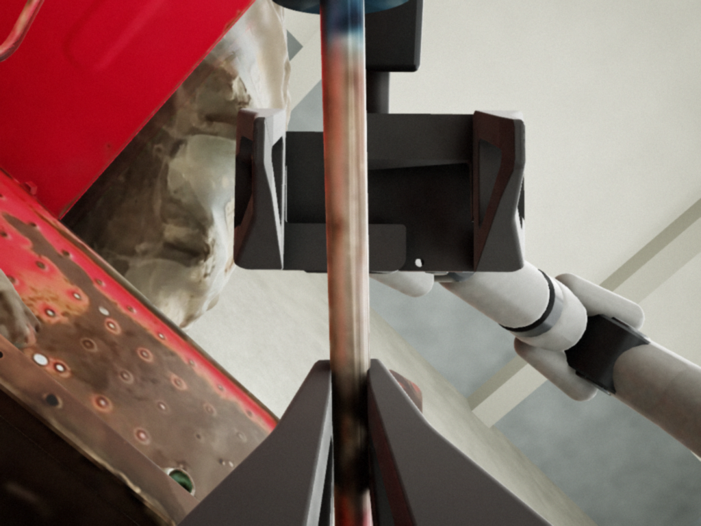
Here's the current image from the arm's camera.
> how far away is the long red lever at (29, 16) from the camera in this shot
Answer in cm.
42
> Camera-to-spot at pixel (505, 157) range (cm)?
17
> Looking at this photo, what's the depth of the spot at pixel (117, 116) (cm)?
57
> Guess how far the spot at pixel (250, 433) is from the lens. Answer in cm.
57
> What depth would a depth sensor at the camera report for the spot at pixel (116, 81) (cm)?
57
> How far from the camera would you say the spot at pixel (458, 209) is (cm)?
26
